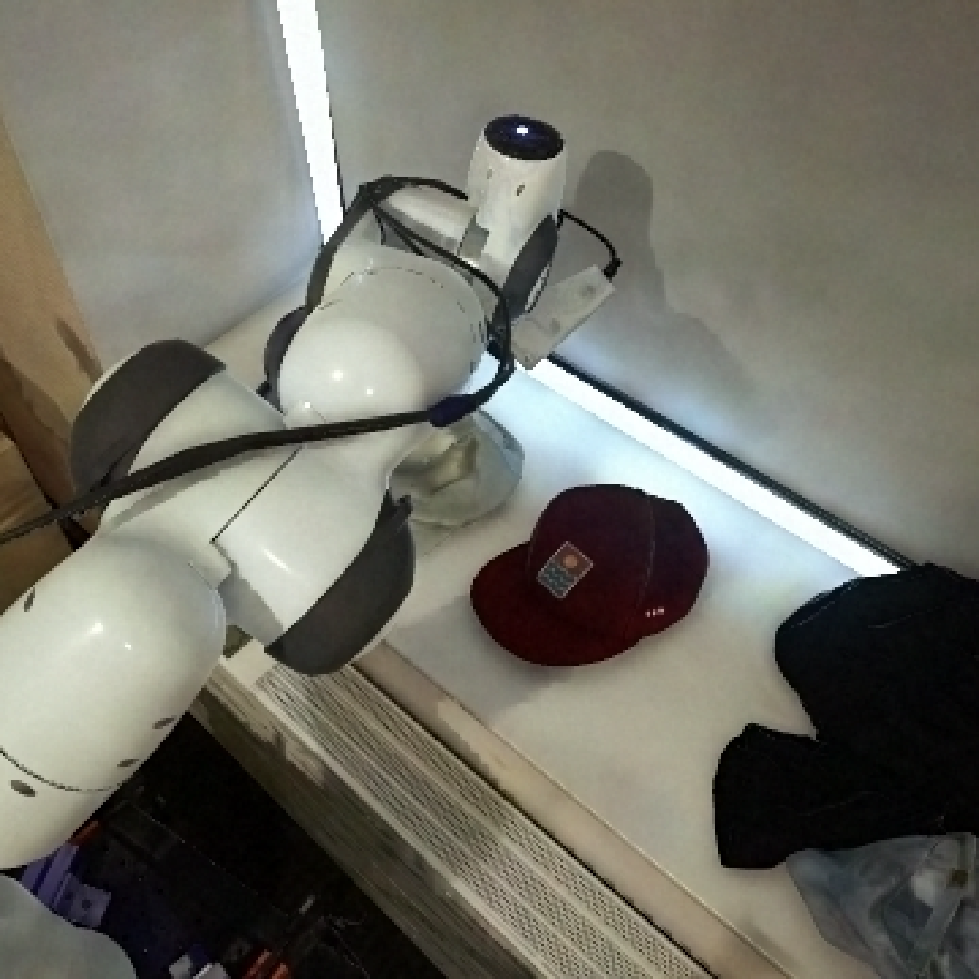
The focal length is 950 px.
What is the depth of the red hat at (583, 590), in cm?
111.2
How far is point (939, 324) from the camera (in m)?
0.835
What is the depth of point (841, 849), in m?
0.853
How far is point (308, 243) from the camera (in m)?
1.477
